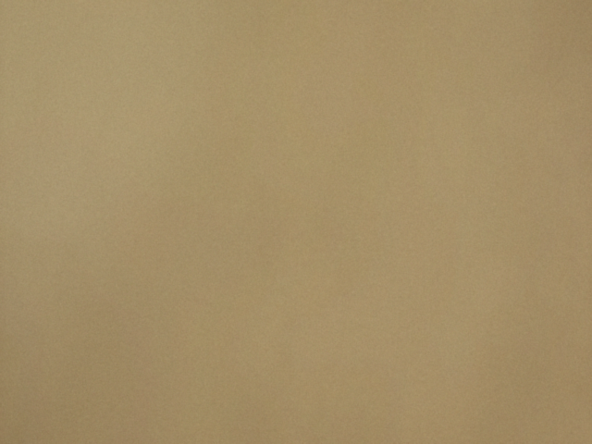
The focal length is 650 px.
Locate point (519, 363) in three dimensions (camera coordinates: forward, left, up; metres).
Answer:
(0.130, -0.045, -0.028)

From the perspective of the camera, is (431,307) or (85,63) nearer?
(85,63)

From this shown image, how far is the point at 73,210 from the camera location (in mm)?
91

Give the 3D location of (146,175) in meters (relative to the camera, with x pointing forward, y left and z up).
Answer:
(0.097, 0.022, 0.007)

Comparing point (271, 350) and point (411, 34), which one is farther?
point (411, 34)

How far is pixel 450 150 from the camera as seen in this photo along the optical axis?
0.128m

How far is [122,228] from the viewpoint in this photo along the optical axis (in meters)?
0.094

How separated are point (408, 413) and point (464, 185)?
1.78 inches

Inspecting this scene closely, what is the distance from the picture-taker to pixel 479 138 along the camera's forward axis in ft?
0.435

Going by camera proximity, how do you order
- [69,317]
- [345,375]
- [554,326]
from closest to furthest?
[69,317] → [345,375] → [554,326]

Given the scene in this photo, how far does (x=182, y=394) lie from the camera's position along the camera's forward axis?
0.313ft

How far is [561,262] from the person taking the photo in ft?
0.461

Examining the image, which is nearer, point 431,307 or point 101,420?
point 101,420

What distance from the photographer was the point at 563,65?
14.9 cm

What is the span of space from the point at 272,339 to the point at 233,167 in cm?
2.8

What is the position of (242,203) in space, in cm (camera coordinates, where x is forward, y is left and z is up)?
(10.4, 0.8, 0.3)

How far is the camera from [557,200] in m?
0.142

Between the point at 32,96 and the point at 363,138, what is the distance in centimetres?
5.6

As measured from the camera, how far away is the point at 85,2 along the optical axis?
0.313 feet

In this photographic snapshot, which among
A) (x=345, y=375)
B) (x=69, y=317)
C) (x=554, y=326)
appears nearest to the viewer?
(x=69, y=317)

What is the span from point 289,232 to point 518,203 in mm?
56

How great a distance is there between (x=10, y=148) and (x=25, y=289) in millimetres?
19
